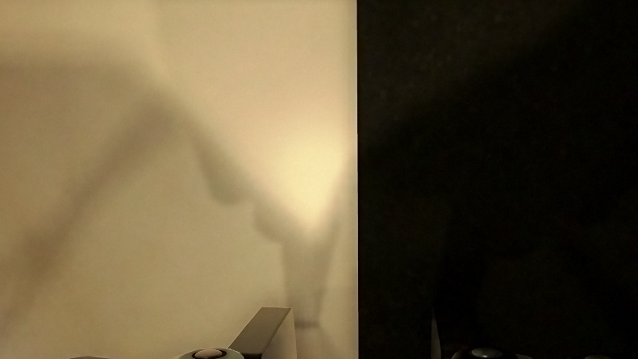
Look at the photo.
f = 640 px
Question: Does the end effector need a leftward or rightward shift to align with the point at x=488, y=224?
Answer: right

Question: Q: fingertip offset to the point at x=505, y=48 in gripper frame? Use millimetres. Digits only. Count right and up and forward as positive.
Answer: [+34, +72, +7]

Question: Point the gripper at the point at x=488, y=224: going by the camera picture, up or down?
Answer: up

